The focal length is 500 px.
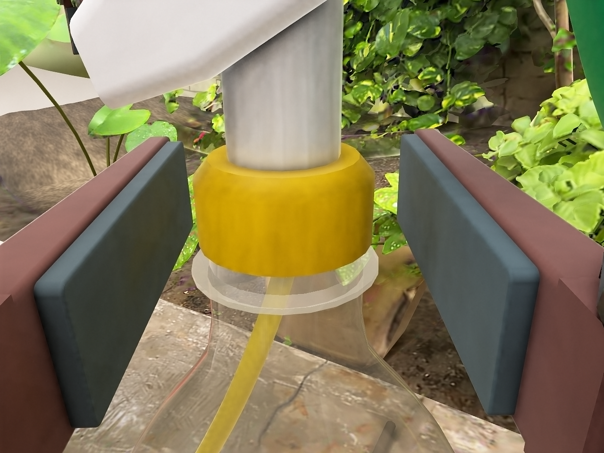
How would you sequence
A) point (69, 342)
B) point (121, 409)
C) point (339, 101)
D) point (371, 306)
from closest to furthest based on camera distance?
point (69, 342) → point (339, 101) → point (121, 409) → point (371, 306)

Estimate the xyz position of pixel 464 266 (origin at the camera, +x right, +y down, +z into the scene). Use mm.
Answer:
(21, 5, 65)

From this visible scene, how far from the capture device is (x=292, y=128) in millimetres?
69

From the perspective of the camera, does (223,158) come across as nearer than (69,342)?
No

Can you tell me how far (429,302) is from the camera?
86.2 centimetres

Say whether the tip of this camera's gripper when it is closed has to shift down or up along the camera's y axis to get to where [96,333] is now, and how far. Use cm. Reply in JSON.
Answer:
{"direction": "down", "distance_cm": 2.3}

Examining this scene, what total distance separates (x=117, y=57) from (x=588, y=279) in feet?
0.19

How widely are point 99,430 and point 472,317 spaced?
0.53 metres

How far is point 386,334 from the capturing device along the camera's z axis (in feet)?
2.27

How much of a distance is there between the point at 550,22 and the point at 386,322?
702 mm

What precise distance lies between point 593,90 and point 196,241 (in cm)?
79.4

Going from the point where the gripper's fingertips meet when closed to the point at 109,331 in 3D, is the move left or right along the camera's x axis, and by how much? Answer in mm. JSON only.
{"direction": "left", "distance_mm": 22}

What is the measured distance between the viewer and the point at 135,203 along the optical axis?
0.07 meters

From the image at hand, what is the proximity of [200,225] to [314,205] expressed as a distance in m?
0.02

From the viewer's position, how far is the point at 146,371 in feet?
1.92

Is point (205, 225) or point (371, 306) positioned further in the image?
point (371, 306)

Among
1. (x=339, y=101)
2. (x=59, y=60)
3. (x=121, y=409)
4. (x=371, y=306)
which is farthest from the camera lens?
(x=59, y=60)

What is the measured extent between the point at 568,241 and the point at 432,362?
27.93 inches

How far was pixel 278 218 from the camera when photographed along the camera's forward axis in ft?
0.22

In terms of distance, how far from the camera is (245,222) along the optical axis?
0.07m

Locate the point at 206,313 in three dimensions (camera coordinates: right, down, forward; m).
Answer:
(-0.168, 0.153, 0.887)

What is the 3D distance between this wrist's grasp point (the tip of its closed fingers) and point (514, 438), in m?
0.48

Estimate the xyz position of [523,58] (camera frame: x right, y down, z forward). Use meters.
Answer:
(0.787, -0.597, 1.788)

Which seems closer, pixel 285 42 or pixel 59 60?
pixel 285 42

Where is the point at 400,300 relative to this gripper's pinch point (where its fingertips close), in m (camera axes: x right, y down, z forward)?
(0.133, 0.110, 0.563)

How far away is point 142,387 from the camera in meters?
0.56

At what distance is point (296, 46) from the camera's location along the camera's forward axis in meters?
0.07
